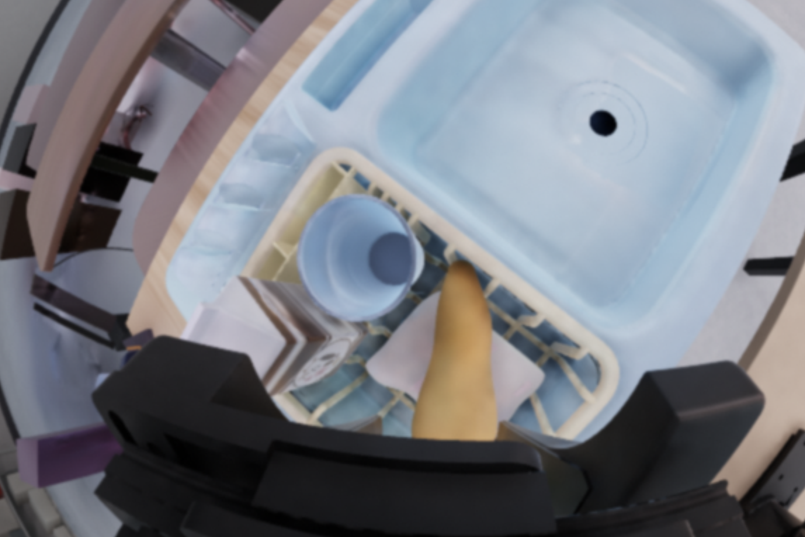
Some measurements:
### What direction, left or right, puts the gripper in line with the blue cup?
left

### What direction, left or right, puts the gripper in line with the yellow dish rack at (318,179)?
left

### What direction, left or right, puts the gripper in line with the point at (358,3)?
left

### What direction, left or right, puts the gripper in line with the point at (736,132)?
right

### What direction, left or right, puts the gripper in line with the point at (637,10)?
right

### Seen from my wrist camera, is the blue cup above or below my line, and how far?
up 5.7 cm

